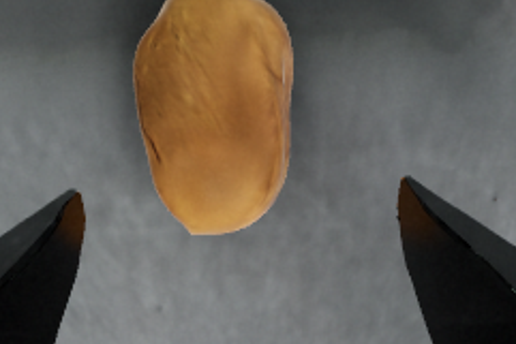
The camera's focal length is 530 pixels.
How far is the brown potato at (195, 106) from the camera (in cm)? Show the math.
True size ≈ 5.1 cm
Endpoints: (137, 106), (289, 106)
Size in the image = 289 − 137 = 152 px
Distance = focal length × true size ÷ size in the image = 530 × 5.1 ÷ 152 = 17.8 cm
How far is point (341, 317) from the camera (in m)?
0.220
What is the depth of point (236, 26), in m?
0.169
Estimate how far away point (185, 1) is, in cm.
17.1
